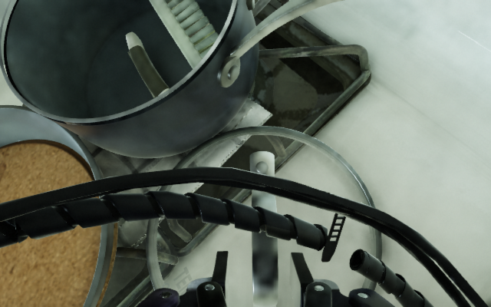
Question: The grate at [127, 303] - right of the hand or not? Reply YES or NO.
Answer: NO.

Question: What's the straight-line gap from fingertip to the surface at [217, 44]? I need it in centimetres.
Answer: 13.0

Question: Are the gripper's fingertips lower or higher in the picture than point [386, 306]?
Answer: Higher.

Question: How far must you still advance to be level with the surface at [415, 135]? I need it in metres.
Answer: 0.083

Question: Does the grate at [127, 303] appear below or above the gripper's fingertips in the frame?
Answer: Below.

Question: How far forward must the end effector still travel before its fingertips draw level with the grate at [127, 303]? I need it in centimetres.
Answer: 5.6

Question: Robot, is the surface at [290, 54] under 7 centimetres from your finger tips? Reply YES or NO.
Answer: NO.

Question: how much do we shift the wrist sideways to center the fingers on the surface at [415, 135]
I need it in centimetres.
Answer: right: 12.5

